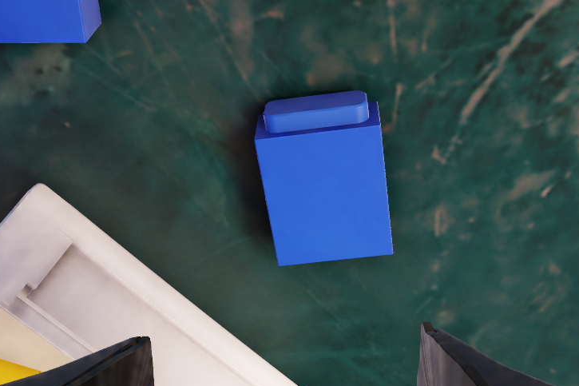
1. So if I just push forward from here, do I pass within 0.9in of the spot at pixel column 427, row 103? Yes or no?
No
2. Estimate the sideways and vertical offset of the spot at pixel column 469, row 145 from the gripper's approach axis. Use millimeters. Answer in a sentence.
The sideways and vertical offset from the gripper's axis to the spot at pixel column 469, row 145 is 47mm to the right and 20mm up.
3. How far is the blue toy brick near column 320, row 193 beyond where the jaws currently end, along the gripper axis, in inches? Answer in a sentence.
The blue toy brick near column 320, row 193 lies ahead of the gripper tips, along the gripper axis, by 2.7in.
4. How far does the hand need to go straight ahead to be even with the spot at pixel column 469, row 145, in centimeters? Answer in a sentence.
Only counting the approach direction, the spot at pixel column 469, row 145 is forward of the fingertip plane by 8.2cm.
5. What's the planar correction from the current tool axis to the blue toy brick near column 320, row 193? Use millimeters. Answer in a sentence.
In the end effector's frame, pointing the fingers straight at the blue toy brick near column 320, row 193 calls for a shift of 6mm to the right and 11mm up.
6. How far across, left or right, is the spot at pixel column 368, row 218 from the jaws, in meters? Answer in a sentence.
The lateral offset of the spot at pixel column 368, row 218 from the gripper fingertips is 0.019m to the right.
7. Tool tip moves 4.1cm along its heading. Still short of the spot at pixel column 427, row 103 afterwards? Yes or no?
Yes
